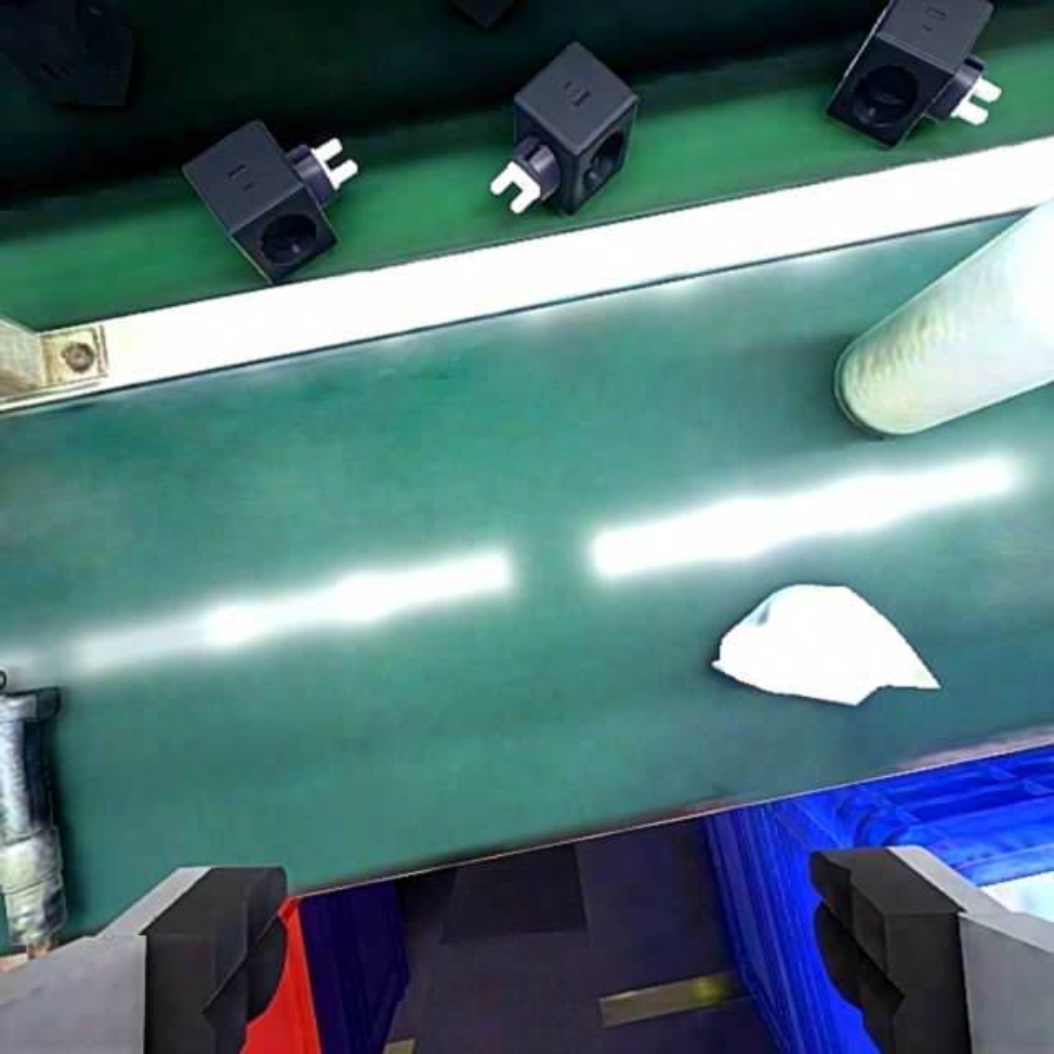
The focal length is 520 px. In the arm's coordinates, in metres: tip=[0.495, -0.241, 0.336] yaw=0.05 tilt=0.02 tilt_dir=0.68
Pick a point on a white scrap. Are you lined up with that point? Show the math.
White scrap: pixel (779, 652)
Going straight down, the gripper lands at: (535, 649)
Gap right in the picture: about 0.141 m
Gap up in the picture: about -0.002 m
Picture right, in the arm's axes = (cos(yaw), sin(yaw)) = (cos(0.05), sin(0.05)) = (0.999, 0.050)
Picture up, in the arm's axes = (-sin(yaw), cos(yaw)) = (-0.050, 0.999)
Move = gap right * picture right + gap up * picture up = 0.141 * (0.999, 0.050) + (-0.002) * (-0.050, 0.999) = (0.141, 0.005) m
New position = tip + move = (0.495, -0.241) + (0.141, 0.005) = (0.636, -0.236) m
Length of the move = sqrt(0.141^2 + 0.005^2) = 0.141 m
Lined up (within 0.02 m)? 0.141 >= 0.02, so no
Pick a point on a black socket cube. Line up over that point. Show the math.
Black socket cube: pixel (237, 175)
Going straight down, the gripper lands at: (535, 649)
Gap right in the picture: about -0.167 m
Gap up in the picture: about 0.300 m
Picture right, in the arm's axes = (cos(yaw), sin(yaw)) = (cos(0.05), sin(0.05)) = (0.999, 0.050)
Picture up, in the arm's axes = (-sin(yaw), cos(yaw)) = (-0.050, 0.999)
Move = gap right * picture right + gap up * picture up = -0.167 * (0.999, 0.050) + 0.300 * (-0.050, 0.999) = (-0.182, 0.291) m
New position = tip + move = (0.495, -0.241) + (-0.182, 0.291) = (0.313, 0.050) m
Length of the move = sqrt((-0.182)^2 + 0.291^2) = 0.343 m
Lined up to begin with (within 0.02 m)? 0.343 >= 0.02, so no
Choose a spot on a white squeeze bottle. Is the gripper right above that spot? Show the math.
White squeeze bottle: pixel (890, 386)
Going straight down, the gripper lands at: (535, 649)
Gap right in the picture: about 0.218 m
Gap up in the picture: about 0.151 m
Picture right, in the arm's axes = (cos(yaw), sin(yaw)) = (cos(0.05), sin(0.05)) = (0.999, 0.050)
Picture up, in the arm's axes = (-sin(yaw), cos(yaw)) = (-0.050, 0.999)
Move = gap right * picture right + gap up * picture up = 0.218 * (0.999, 0.050) + 0.151 * (-0.050, 0.999) = (0.210, 0.162) m
New position = tip + move = (0.495, -0.241) + (0.210, 0.162) = (0.705, -0.079) m
Length of the move = sqrt(0.210^2 + 0.162^2) = 0.265 m
Lined up (within 0.02 m)? 0.265 >= 0.02, so no
